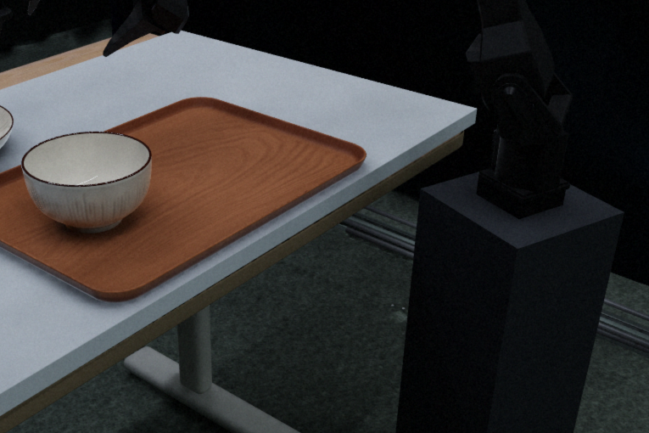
Give your best guess for how wide the white bowl at <82, 183> is. No need to be exact. Write numbers in words. Answer: Eleven centimetres.
What's the range from the camera to the brown wood grain tray at <259, 162>? No need to be exact. Write numbers in words. Answer: Ninety-nine centimetres.
